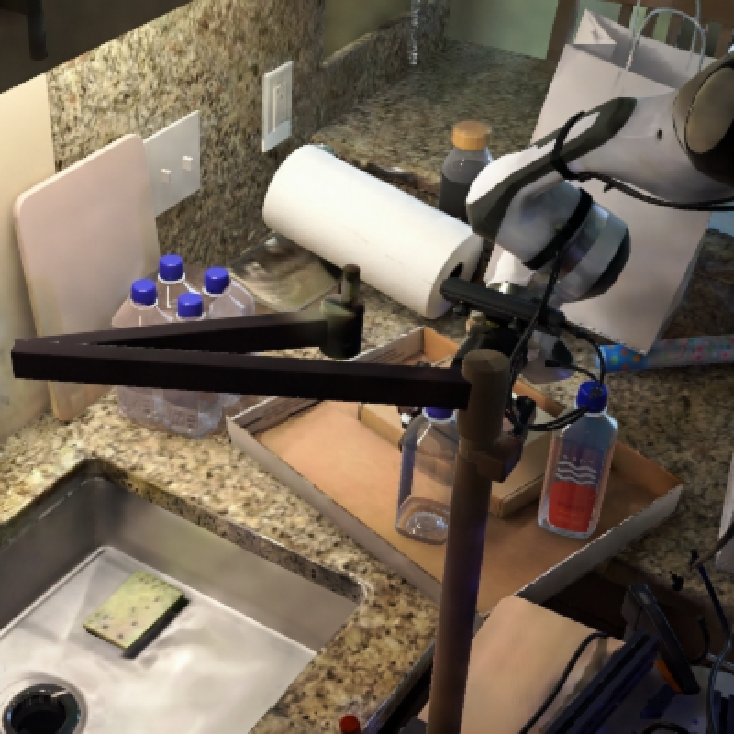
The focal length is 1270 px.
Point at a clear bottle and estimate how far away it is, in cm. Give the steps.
Pixel: (593, 432)
Edge pixels: (547, 463), (607, 475)
Apparent span = sqrt((607 - 547)**2 + (475 - 463)**2) = 61 px
Real span ~ 6.1 cm
Distance = focal length * real span / apparent span = 1270 * 6.1 / 61 = 127.0 cm
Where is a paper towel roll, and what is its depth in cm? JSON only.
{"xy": [400, 243], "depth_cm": 166.2}
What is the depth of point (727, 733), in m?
1.05
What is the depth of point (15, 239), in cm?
142.5
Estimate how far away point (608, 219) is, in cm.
134.4
